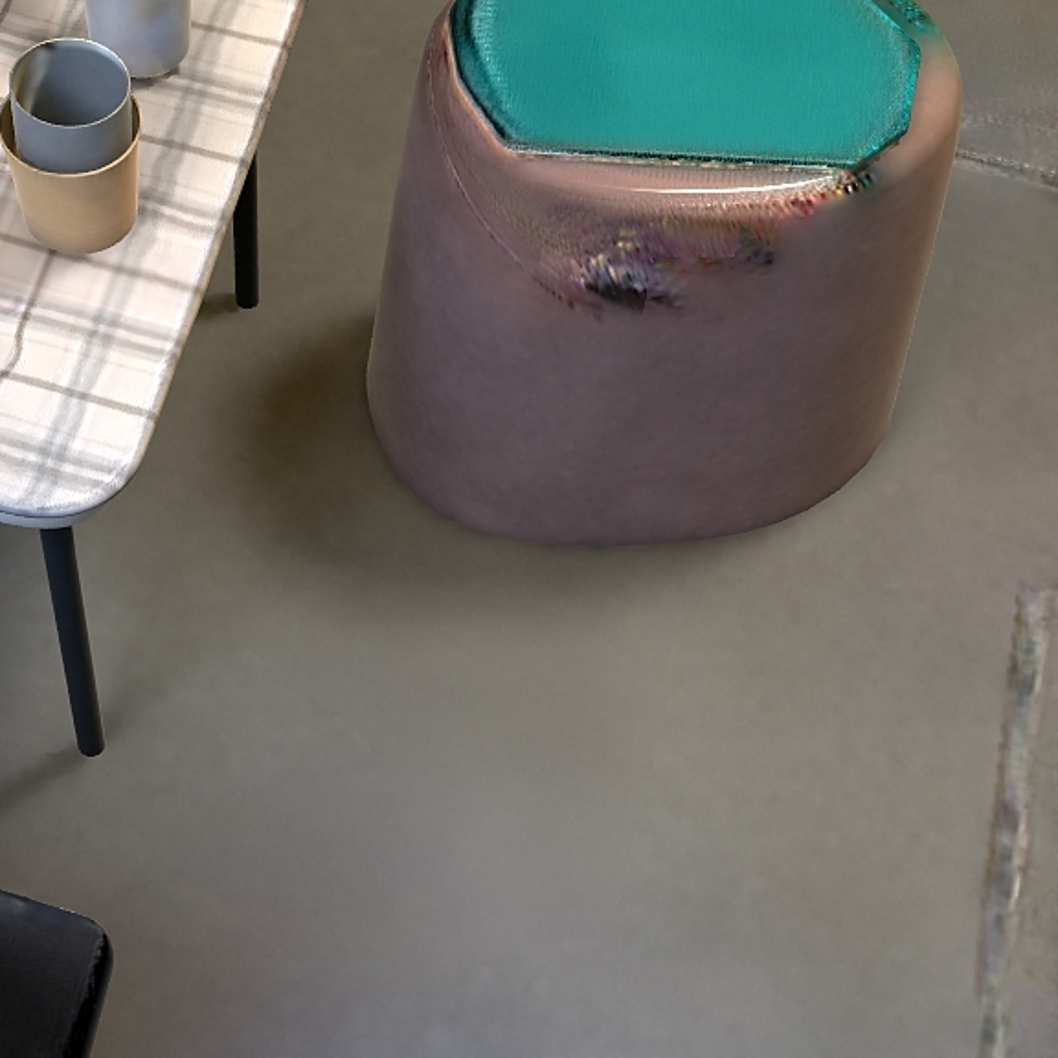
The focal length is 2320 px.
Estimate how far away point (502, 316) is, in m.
1.776
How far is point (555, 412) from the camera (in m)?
1.860
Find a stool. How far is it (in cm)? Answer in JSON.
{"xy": [526, 344], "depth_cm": 179.4}
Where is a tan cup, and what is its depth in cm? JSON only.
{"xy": [87, 204], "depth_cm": 145.8}
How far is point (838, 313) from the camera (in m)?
1.819
